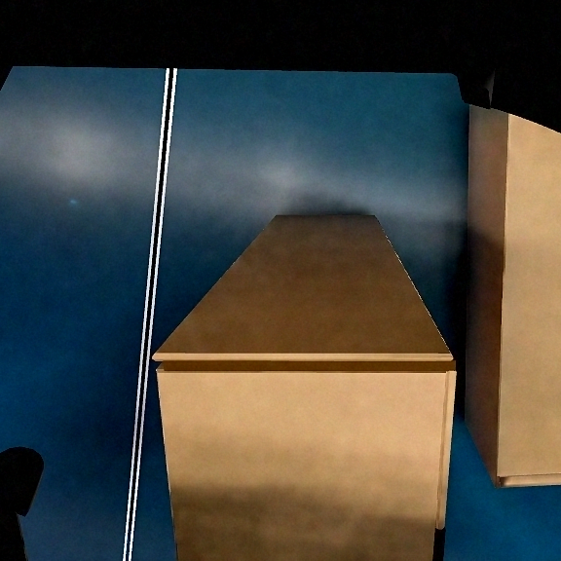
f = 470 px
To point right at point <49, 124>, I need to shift 5.8 inches to the left and 4.0 inches up.
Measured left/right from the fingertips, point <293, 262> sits 0.4 inches to the left.
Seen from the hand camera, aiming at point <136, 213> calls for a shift up.
